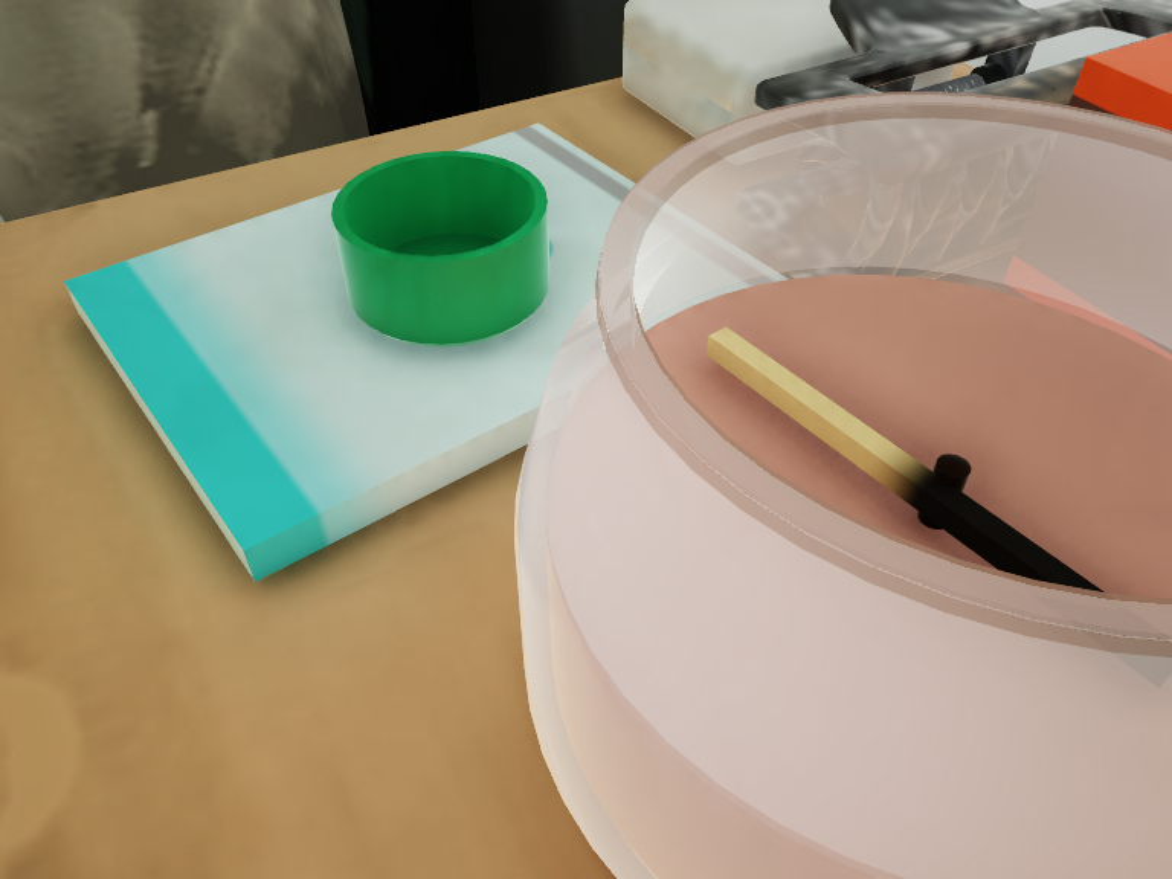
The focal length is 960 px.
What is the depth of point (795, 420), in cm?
8.2
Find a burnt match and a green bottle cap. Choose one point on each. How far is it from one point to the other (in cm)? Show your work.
Burnt match: pixel (920, 496), depth: about 7.4 cm
Green bottle cap: pixel (476, 257), depth: about 12.6 cm
Offset across the image: about 4.9 cm
Depth offset = 12.6 - 7.4 = 5.2 cm
Total distance = sqrt(offset across the image^2 + depth offset^2) = sqrt(4.9^2 + 5.2^2) = 7.1 cm
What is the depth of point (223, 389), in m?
0.130
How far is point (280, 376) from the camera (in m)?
0.132
